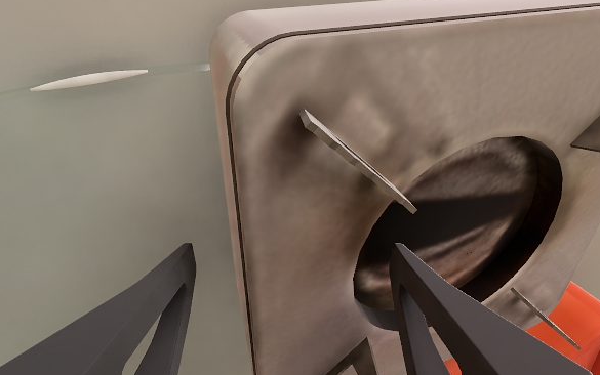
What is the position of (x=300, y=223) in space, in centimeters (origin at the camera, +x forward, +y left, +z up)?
(12.1, 0.0, -1.1)

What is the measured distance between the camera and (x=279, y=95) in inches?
3.82

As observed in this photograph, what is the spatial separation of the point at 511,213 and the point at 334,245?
96 millimetres

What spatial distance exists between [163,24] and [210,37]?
20mm

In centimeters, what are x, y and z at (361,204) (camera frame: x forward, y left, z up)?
(12.5, -1.9, -0.5)

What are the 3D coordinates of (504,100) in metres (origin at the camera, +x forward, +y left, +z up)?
(0.124, -0.062, 0.027)

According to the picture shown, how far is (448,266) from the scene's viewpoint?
18.5 centimetres

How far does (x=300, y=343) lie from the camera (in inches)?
6.06

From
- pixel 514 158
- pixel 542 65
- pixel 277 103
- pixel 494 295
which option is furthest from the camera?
pixel 494 295

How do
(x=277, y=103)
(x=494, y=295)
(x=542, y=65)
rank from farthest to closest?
(x=494, y=295) > (x=542, y=65) > (x=277, y=103)

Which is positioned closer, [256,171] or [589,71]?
[256,171]

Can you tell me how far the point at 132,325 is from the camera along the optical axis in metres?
0.10

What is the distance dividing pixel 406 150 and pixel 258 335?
82mm

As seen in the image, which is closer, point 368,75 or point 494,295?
point 368,75

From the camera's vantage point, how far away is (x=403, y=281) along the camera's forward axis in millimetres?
136

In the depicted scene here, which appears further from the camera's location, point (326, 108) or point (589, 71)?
point (589, 71)

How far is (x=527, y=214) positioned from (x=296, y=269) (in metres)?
0.12

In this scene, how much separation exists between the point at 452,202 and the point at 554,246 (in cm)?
6.2

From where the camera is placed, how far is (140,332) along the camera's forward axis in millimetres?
103

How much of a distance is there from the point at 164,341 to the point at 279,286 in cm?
4.1

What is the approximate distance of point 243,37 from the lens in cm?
10.8

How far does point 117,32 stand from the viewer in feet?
0.52

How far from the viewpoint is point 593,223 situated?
187mm
